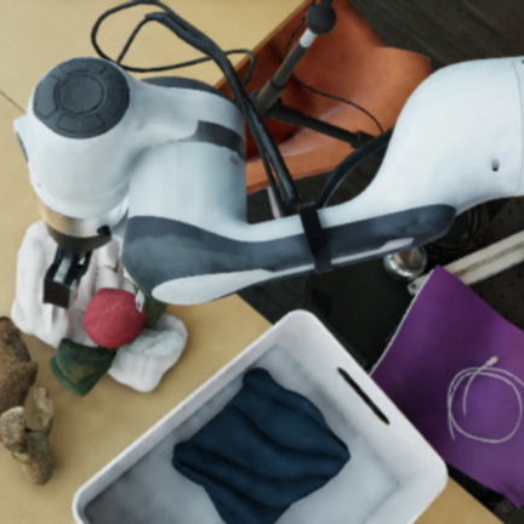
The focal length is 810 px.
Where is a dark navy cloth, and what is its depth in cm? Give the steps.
Location: (271, 459)
Opposite edges: (212, 502), (312, 402)
Span in pixels = sqrt((312 - 212)^2 + (502 - 402)^2) = 141 px
Real span: about 18.7 cm
Distance = focal length * real span / span in pixels = 810 * 18.7 / 141 = 107.4 cm
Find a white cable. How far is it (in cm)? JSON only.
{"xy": [495, 358], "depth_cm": 119.2}
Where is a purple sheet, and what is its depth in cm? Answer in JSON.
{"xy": [420, 360], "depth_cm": 115.0}
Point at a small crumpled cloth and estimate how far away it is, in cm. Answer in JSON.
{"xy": [172, 342], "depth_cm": 110.0}
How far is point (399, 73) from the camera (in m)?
1.36
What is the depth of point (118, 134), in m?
0.59
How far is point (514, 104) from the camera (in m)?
0.59
